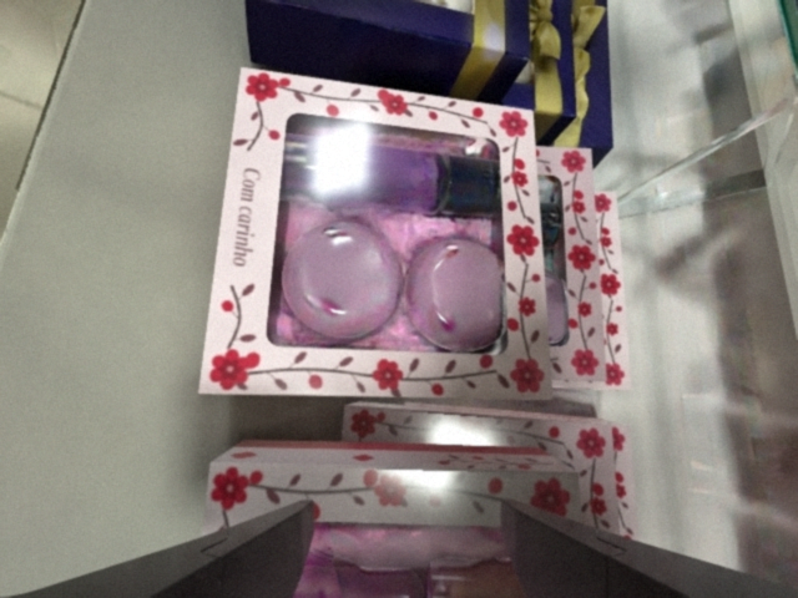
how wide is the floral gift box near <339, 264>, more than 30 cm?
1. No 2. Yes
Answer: 1.
